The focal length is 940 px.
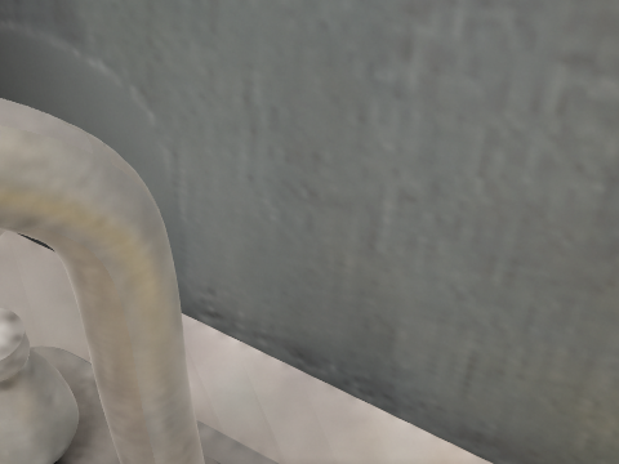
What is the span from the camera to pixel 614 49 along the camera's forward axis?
0.545ft

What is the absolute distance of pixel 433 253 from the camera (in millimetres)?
226

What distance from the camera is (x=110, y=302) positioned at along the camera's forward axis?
0.159 meters

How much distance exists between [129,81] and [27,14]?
1.33 inches

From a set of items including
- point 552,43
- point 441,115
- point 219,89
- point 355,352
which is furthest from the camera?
point 355,352

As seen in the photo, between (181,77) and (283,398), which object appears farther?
(283,398)

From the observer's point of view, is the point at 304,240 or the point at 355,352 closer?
the point at 304,240

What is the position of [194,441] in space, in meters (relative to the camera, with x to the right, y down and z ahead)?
(-0.025, 0.045, 0.203)

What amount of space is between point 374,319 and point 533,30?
0.346ft

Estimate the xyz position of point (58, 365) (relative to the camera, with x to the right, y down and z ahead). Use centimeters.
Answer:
(-7.2, 3.9, 27.1)

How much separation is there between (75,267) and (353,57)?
0.079m

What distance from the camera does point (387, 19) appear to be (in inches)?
7.41

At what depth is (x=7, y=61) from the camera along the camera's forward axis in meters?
0.268

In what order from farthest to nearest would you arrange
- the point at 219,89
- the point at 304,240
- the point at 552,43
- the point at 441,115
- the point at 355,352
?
1. the point at 355,352
2. the point at 304,240
3. the point at 219,89
4. the point at 441,115
5. the point at 552,43

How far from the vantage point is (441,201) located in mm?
213

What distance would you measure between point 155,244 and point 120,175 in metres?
0.016

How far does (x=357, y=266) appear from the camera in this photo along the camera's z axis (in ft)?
0.801

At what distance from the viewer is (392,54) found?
193 mm

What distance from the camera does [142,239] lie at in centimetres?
15.2

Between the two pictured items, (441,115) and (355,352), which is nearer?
(441,115)

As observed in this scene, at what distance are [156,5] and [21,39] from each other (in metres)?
0.057

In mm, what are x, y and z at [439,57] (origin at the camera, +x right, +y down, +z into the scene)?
(26, -35, 187)

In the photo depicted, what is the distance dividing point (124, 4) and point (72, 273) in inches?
3.69
